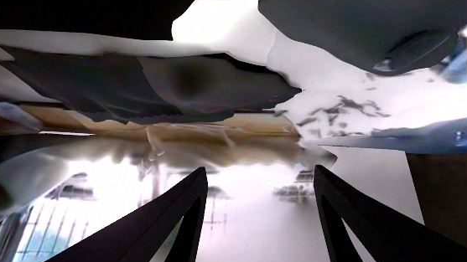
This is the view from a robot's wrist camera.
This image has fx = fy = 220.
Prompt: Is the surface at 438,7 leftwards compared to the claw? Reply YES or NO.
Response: NO.

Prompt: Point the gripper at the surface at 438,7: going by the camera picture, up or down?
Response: Up.

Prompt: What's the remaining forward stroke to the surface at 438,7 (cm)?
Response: 31.6 cm.

